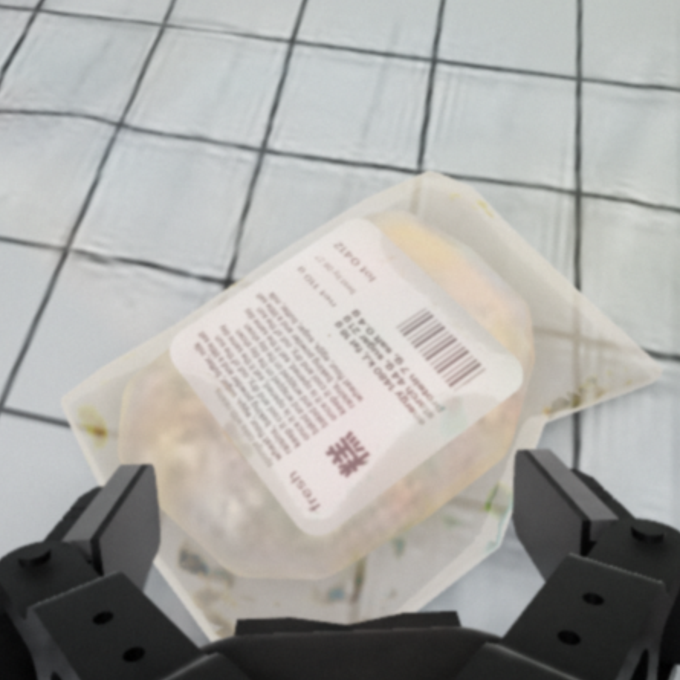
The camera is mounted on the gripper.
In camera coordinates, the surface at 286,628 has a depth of 0.083 metres.
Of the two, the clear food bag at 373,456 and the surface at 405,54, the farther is the surface at 405,54.
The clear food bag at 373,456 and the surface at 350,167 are 0.119 metres apart.
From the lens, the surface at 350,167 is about 0.222 metres away.
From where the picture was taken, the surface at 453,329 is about 0.159 metres away.
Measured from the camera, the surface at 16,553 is 0.100 metres away.
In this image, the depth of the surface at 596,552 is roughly 0.097 metres.
